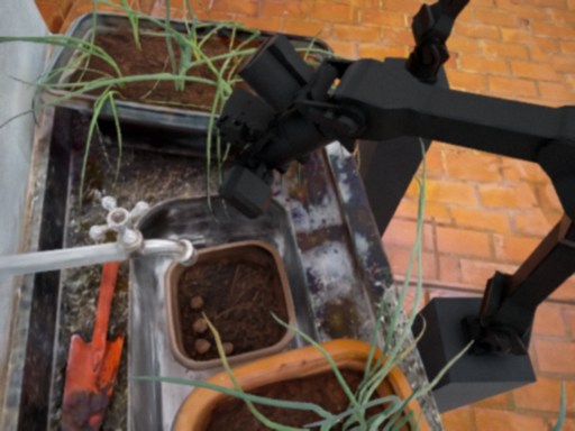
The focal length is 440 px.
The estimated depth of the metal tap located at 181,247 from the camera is 45 cm.
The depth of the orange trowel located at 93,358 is 67 cm.
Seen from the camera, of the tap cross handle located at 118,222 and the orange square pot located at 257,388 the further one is the orange square pot.
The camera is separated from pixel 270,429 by 45 cm.
